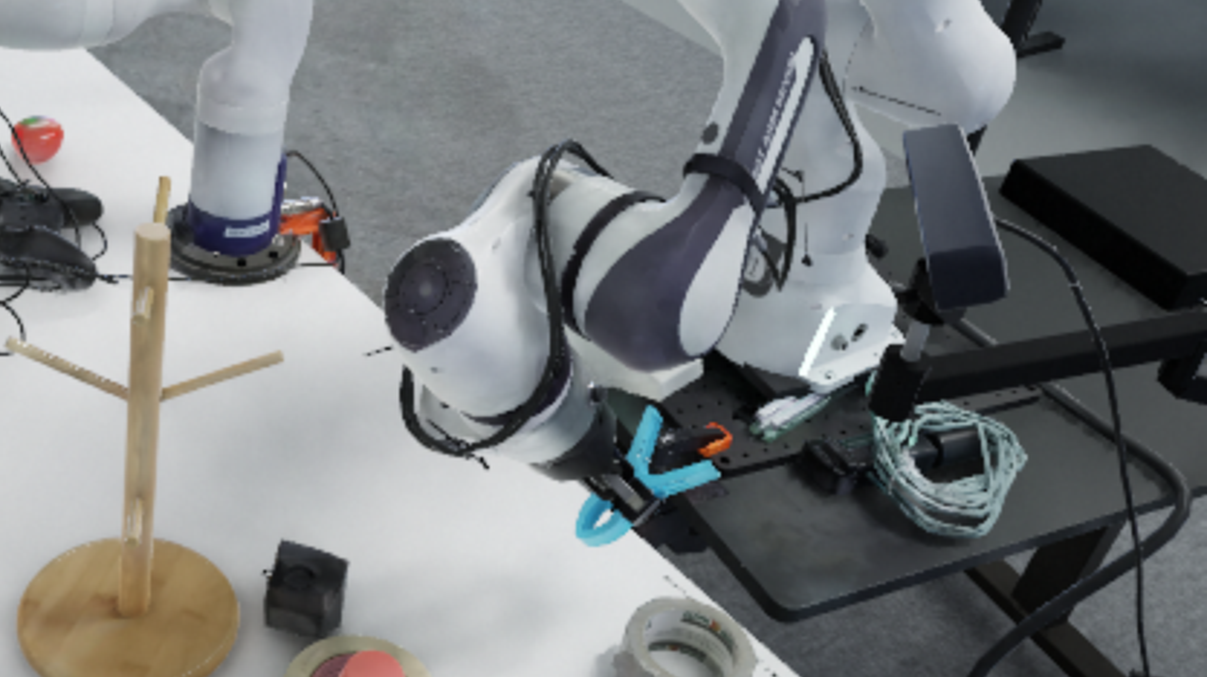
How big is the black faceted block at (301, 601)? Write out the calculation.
True span ≈ 6.7 cm
Edge pixels: (295, 633), (312, 546)
Apparent span = √((312 − 295)² + (633 − 546)²) = 89 px
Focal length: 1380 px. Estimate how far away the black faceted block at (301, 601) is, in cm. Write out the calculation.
Distance = focal length × true span ÷ apparent span = 1380 × 6.7 ÷ 89 = 103.9 cm
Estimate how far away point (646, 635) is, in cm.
110.3
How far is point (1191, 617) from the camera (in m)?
2.428
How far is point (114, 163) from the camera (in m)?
1.636
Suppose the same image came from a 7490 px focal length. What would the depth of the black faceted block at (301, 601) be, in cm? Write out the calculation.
Distance = focal length × true span ÷ apparent span = 7490 × 6.7 ÷ 89 = 563.9 cm
